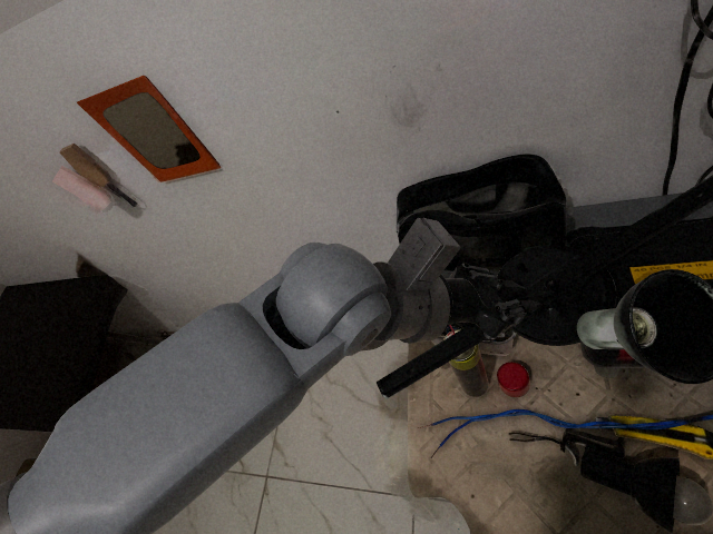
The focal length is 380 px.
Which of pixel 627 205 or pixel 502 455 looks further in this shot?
pixel 627 205

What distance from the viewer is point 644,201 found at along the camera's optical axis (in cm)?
78.0

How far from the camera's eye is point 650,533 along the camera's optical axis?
0.553 metres

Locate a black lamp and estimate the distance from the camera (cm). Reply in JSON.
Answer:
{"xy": [625, 477], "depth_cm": 55.2}

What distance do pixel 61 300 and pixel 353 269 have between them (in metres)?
1.719

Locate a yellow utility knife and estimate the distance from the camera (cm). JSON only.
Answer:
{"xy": [691, 443], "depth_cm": 57.8}

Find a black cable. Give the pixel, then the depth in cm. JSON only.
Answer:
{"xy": [676, 117], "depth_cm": 60.8}

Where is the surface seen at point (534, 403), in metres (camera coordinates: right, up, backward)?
(0.326, -0.250, -0.693)

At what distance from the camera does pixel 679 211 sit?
46.9 cm

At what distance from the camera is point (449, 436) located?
70.2 centimetres

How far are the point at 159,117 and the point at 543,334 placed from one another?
0.826 meters

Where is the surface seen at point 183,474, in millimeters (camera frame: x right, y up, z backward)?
(-109, -131, -238)

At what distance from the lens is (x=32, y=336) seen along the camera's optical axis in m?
1.470

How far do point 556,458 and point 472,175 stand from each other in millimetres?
542

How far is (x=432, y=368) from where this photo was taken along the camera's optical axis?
49.7 cm

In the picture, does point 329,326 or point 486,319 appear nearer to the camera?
point 329,326

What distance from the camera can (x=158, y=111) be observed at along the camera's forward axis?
2.560 ft

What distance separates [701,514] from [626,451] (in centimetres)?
12.2

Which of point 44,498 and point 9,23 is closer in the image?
point 44,498

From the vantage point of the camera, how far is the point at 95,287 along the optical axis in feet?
4.901
